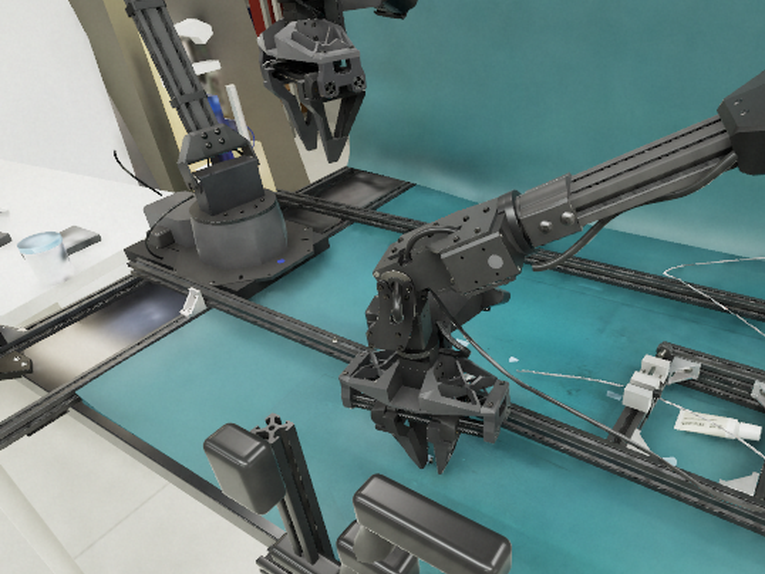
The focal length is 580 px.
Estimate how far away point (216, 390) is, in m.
0.687
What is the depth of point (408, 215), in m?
1.045
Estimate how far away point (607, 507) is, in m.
0.526
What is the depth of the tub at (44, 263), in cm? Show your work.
Physical span ~ 8.8 cm
Edge pixels: (35, 233), (55, 284)
Span in the image = sqrt((55 - 35)**2 + (284 - 233)**2) = 55 px
Depth = focal length * physical span / span in the image = 580 * 8.8 / 55 = 92.8 cm
